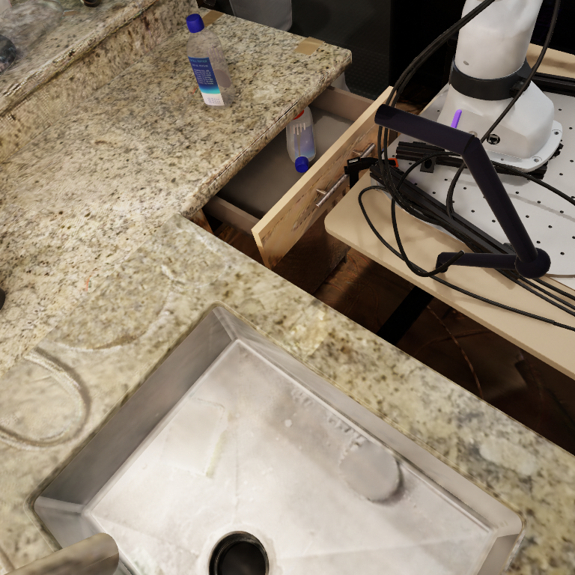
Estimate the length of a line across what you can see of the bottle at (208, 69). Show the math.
Physical span ≈ 6.9 cm
Edge pixels: (194, 74), (226, 63)
Span in the image = sqrt((226 - 194)^2 + (74 - 63)^2) = 34 px
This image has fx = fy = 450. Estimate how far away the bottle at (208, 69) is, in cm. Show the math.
Distance from the camera = focal length * physical span / span in the image = 450 * 6.9 / 34 = 91.3 cm
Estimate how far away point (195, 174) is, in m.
0.883
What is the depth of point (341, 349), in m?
0.640
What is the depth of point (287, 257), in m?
1.305
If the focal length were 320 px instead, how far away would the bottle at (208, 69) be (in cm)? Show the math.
Distance from the camera = focal length * physical span / span in the image = 320 * 6.9 / 34 = 64.9 cm
